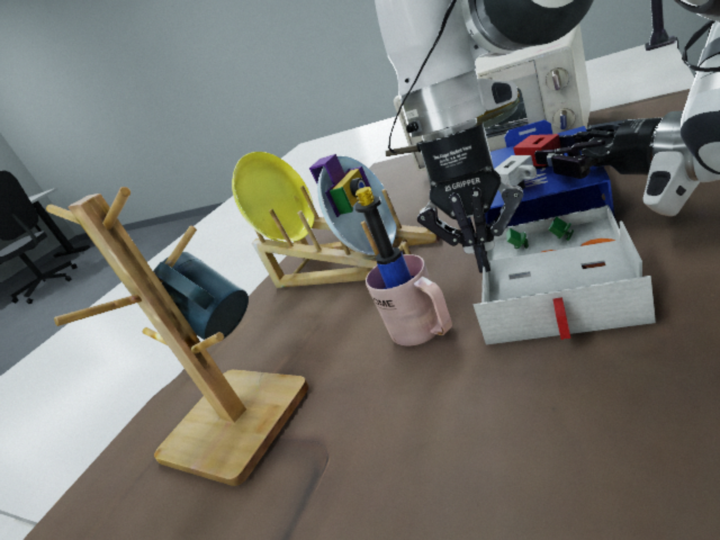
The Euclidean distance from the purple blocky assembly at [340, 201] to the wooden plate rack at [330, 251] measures 4.0 inches.
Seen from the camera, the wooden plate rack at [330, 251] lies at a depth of 32.8 inches.
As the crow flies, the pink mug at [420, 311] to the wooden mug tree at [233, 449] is 11.1 inches.
